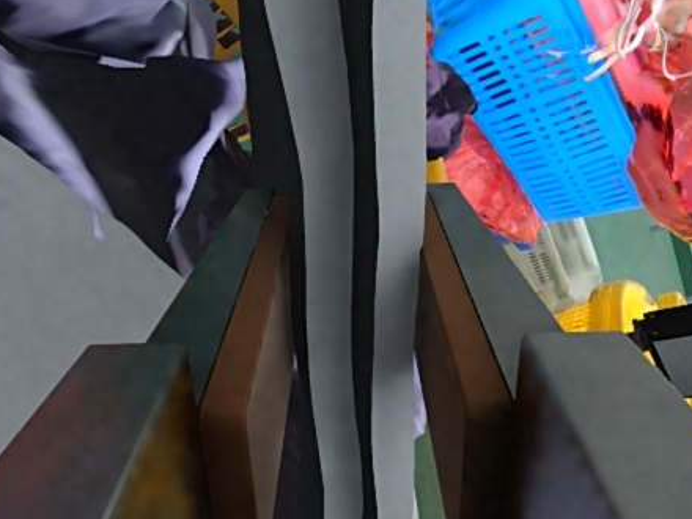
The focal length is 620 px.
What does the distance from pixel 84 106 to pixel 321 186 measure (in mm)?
189

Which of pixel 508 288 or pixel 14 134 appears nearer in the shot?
pixel 508 288

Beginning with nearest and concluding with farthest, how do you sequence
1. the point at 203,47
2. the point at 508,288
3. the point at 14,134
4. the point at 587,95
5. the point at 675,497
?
the point at 675,497 < the point at 508,288 < the point at 14,134 < the point at 203,47 < the point at 587,95

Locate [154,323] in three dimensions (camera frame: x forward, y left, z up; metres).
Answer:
(0.202, 0.062, -0.021)

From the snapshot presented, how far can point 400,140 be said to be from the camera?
0.056 m

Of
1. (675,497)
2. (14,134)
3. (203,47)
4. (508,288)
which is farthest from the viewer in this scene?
(203,47)

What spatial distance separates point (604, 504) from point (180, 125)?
0.228m

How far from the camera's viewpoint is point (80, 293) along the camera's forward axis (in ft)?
0.596

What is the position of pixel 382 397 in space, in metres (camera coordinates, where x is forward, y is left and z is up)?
(0.066, -0.004, -0.015)

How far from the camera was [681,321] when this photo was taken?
757 mm

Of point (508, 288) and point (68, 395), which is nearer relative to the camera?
point (68, 395)

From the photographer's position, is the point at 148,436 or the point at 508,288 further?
the point at 508,288

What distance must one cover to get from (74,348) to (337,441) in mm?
127

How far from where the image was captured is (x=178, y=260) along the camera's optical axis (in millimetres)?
306

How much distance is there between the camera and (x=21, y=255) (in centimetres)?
16.9

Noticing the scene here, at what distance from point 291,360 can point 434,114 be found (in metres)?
0.579

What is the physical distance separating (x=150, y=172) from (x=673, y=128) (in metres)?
0.702

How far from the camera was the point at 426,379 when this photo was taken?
0.198 ft

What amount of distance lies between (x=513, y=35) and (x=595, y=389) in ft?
2.626

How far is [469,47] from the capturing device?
2.573ft

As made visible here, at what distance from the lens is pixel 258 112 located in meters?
0.168

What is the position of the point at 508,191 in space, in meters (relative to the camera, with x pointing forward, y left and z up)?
(0.925, -0.241, 0.100)

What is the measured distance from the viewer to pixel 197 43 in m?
0.332
